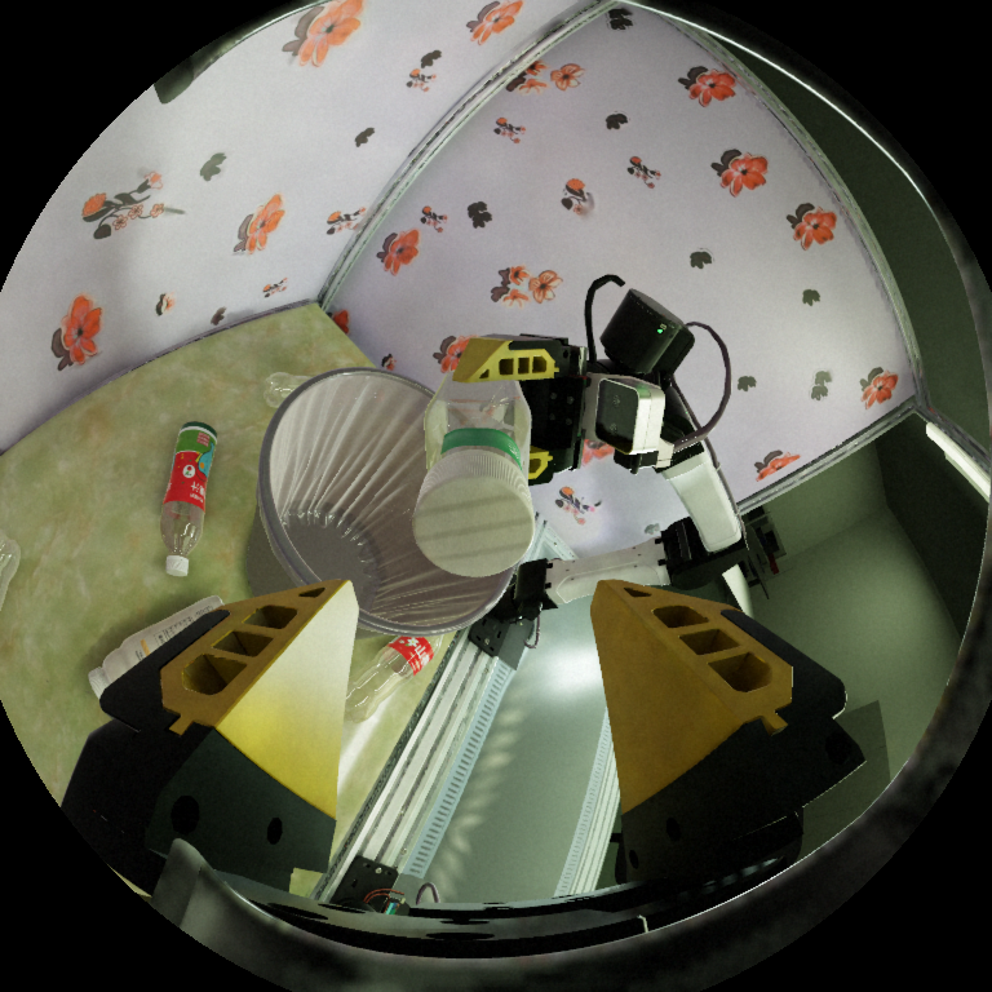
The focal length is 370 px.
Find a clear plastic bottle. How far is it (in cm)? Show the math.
Location: (474, 408)
Edge pixels: (423, 422), (530, 430)
Apparent size = √((530 − 423)² + (430 − 422)²) = 107 px
True size ≈ 4.9 cm
Depth = focal length × true size ÷ apparent size = 370 × 4.9 ÷ 107 = 16.9 cm
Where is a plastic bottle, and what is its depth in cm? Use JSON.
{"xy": [184, 509], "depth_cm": 33.2}
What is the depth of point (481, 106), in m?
0.42
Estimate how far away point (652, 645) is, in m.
0.07
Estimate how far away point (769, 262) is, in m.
0.45
